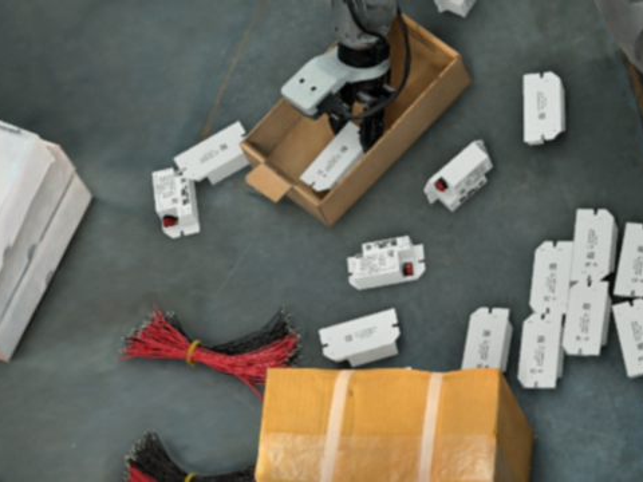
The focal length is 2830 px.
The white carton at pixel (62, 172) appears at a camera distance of 10.1 feet.
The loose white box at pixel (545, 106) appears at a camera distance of 9.9 feet.
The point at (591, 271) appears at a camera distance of 9.6 feet.
